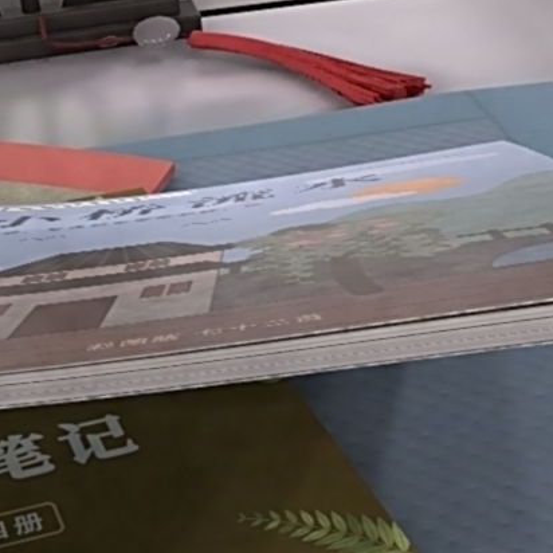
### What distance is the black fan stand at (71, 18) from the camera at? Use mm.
Approximately 604mm.

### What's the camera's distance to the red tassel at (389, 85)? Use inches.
I'd say 20.5in.

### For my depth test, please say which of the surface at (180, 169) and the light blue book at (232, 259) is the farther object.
The surface at (180, 169), by depth.

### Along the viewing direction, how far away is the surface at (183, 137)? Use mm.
That's 494mm.

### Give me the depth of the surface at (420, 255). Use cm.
The depth is 22.2cm.

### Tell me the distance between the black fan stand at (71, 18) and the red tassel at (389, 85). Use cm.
About 16.7cm.

